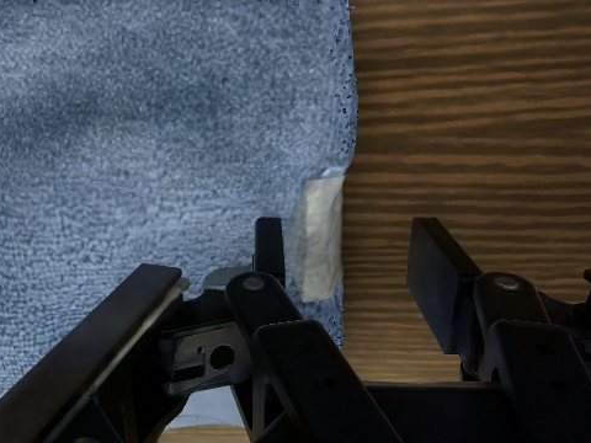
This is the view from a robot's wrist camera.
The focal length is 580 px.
- in-plane offset from the tool axis to the surface at (192, 220): Left by 4.5 cm and up by 0.4 cm
- claw alignment to the surface at (510, 115): Right by 5.9 cm and up by 3.0 cm
- the surface at (62, 31) lateral offset from the fingertips: Left by 8.0 cm
- EE vertical move in image to aim at the surface at (62, 31): Up
- jaw tips to the surface at (62, 31) forward along the tool axis: 1.3 cm
